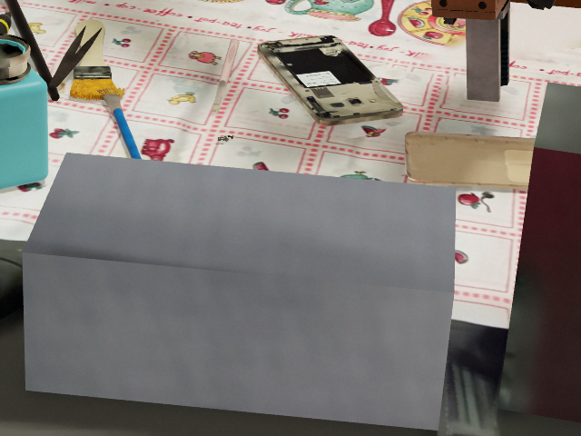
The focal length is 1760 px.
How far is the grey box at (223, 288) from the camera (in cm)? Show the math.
True size ≈ 23.6 cm
Edges: (22, 270), (451, 309)
Size in pixels = √((451 − 22)² + (309 − 270)²) = 431 px
Depth = focal length × true size / size in pixels = 1760 × 23.6 / 431 = 96.4 cm
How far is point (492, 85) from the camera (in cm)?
125.6
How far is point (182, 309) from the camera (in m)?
0.968
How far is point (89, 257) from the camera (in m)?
0.959
